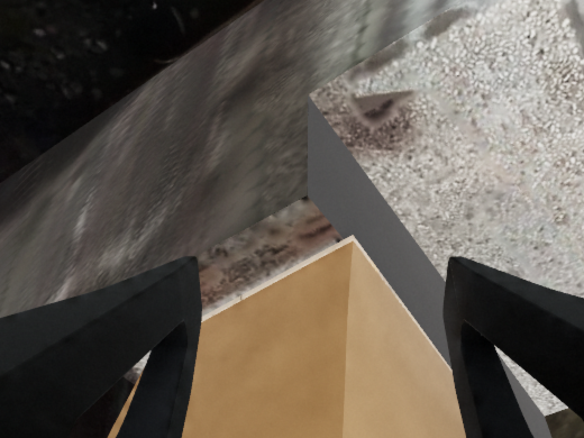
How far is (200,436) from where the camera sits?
46.7 centimetres

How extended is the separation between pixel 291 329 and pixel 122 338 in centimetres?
43.9

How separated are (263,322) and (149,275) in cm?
46.2

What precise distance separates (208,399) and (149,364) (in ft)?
1.366

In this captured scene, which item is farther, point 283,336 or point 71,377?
point 283,336

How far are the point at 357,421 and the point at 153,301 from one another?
13.17 inches

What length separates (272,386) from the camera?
0.460m

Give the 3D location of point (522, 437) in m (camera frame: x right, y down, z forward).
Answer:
(0.038, 0.036, 0.098)

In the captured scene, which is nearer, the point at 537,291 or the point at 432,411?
the point at 537,291

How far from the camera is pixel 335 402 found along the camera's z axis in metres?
0.405

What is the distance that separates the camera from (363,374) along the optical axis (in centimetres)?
44.1

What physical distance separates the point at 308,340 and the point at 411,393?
9.6cm

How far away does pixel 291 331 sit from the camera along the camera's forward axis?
508mm

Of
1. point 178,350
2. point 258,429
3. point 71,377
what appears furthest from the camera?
point 258,429

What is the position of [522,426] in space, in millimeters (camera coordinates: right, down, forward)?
(38, 34, 99)

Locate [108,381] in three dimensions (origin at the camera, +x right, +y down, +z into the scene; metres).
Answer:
(-0.022, 0.020, 0.075)

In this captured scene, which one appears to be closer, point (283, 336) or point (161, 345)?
point (161, 345)

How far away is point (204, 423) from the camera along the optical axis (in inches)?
18.79

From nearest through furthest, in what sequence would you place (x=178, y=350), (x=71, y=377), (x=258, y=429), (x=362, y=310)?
(x=71, y=377)
(x=178, y=350)
(x=258, y=429)
(x=362, y=310)

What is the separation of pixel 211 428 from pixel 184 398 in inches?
14.92

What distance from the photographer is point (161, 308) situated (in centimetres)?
9.6

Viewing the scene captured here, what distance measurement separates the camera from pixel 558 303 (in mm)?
77

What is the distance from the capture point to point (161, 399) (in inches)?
4.12
